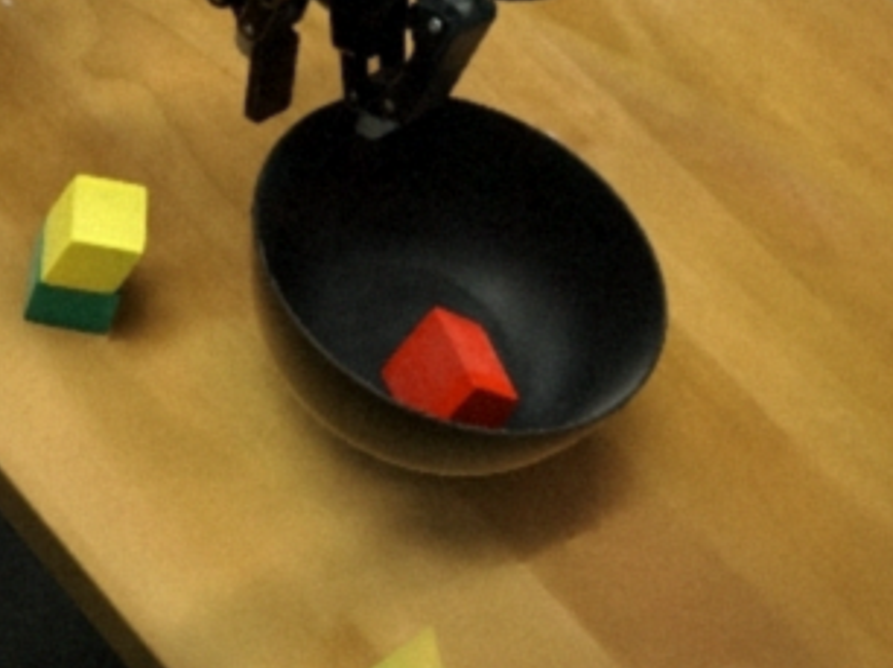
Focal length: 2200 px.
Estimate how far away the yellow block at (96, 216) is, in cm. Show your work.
True size: about 4.2 cm
Opposite edges: (87, 288), (102, 178)
Size in the image = sqrt((102 - 87)^2 + (288 - 178)^2) = 111 px
Distance from the camera = focal length * true size / size in the image = 2200 * 4.2 / 111 = 83.2 cm
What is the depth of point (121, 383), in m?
0.838
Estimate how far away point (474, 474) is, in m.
0.839
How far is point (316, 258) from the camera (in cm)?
90.7
